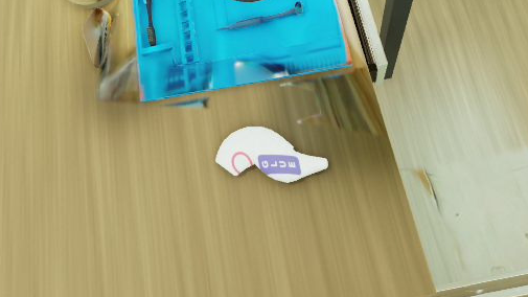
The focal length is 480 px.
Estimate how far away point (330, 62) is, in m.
0.671
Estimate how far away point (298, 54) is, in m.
0.682
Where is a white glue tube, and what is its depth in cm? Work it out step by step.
Position in the image: (235, 154)
Edges: (219, 147), (323, 161)
Apparent size = √((323 - 219)² + (161 - 147)²) = 105 px
Real size ≈ 13.7 cm
Depth = focal length · real size / apparent size = 480 · 13.7 / 105 = 62.6 cm
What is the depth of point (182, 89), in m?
0.693
